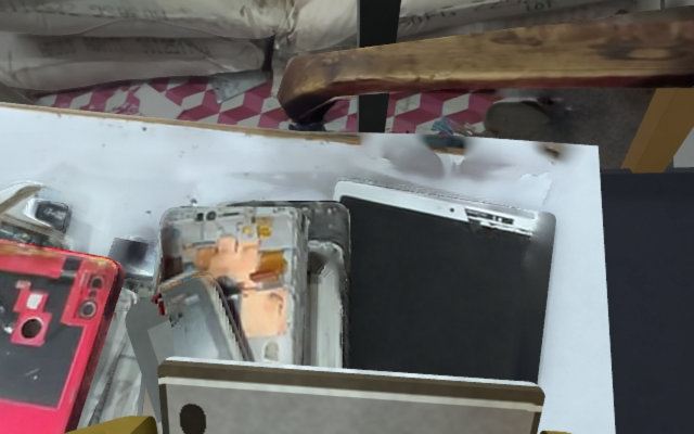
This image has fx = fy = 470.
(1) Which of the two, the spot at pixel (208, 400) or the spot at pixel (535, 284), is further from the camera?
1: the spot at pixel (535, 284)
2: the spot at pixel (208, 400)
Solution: 1: the spot at pixel (535, 284)
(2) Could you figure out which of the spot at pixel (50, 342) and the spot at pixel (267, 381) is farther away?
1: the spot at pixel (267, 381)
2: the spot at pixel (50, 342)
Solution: 2: the spot at pixel (50, 342)
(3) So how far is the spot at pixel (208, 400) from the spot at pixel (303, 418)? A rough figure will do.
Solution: 2 centimetres.
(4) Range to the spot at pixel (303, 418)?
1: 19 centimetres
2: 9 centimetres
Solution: 2: 9 centimetres
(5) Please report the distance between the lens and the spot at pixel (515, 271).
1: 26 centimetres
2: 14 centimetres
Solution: 1: 26 centimetres
